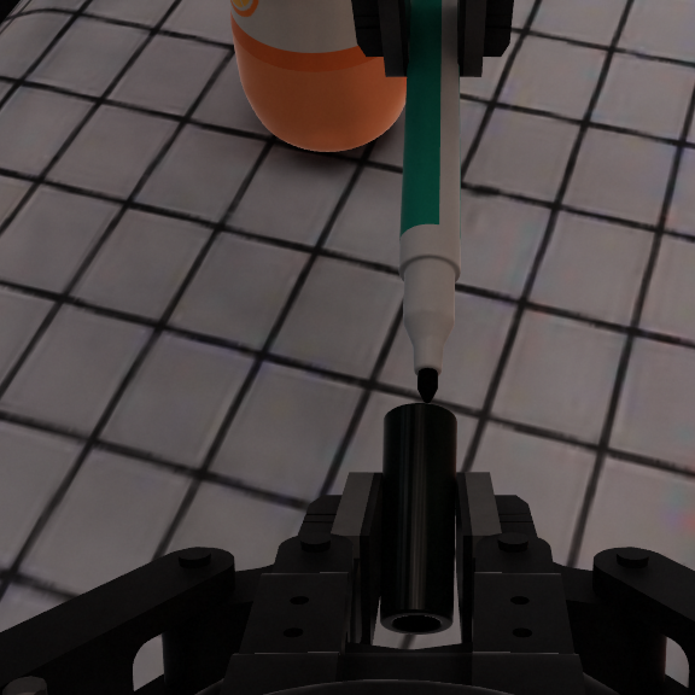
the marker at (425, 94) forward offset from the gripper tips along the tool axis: 7.4 cm
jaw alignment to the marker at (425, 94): right by 0.1 cm; up by 8.7 cm
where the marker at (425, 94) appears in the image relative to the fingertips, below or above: above
